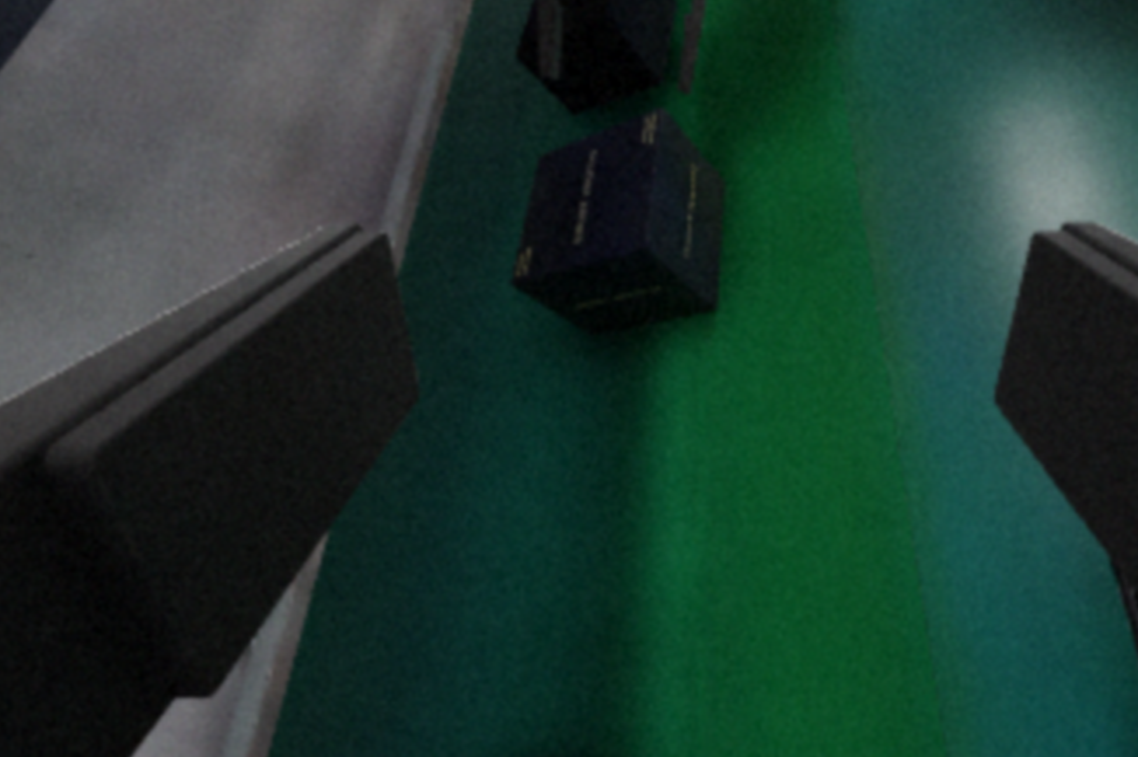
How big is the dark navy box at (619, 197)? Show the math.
Real span ≈ 12.2 cm
Edges: (612, 331), (624, 122)
Span in pixels = √((624 − 612)² + (331 − 122)²) = 209 px
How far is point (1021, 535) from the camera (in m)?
0.242
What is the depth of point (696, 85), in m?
0.466
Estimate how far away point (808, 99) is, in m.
0.399
